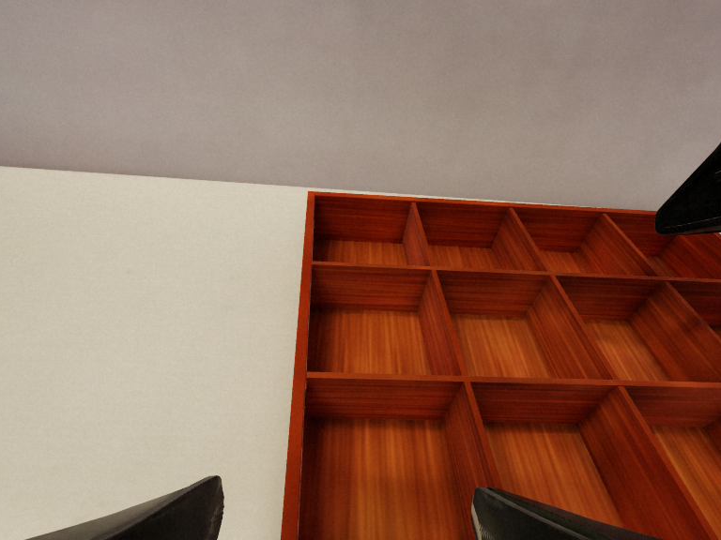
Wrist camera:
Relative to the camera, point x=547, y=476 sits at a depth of 8.5 inches.
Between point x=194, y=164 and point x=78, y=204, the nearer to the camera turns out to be point x=78, y=204.
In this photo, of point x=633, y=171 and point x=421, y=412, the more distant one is point x=633, y=171.
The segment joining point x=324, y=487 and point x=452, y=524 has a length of 2.6 inches.
